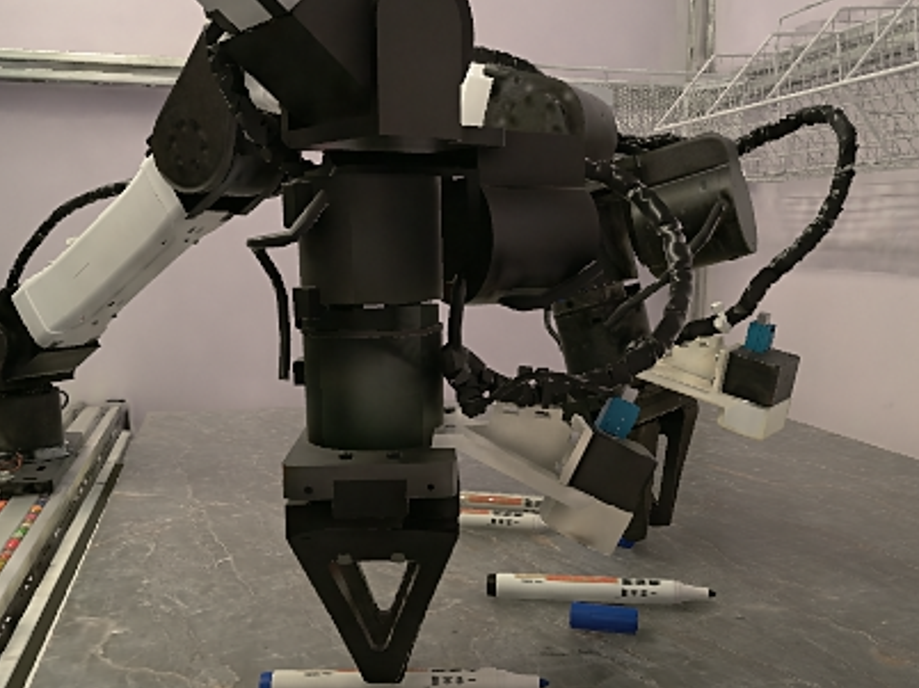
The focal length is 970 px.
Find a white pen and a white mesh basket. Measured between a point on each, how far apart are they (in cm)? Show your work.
White pen: pixel (638, 588), depth: about 53.4 cm
White mesh basket: pixel (600, 92), depth: about 118.7 cm
Offset in the image plane: about 52.4 cm
Depth offset = 118.7 - 53.4 = 65.3 cm
Straight-line distance = sqrt(offset in the image plane^2 + depth offset^2) = sqrt(52.4^2 + 65.3^2) = 83.7 cm
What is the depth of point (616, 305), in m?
0.58
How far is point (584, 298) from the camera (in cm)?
58.2
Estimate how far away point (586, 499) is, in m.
0.40
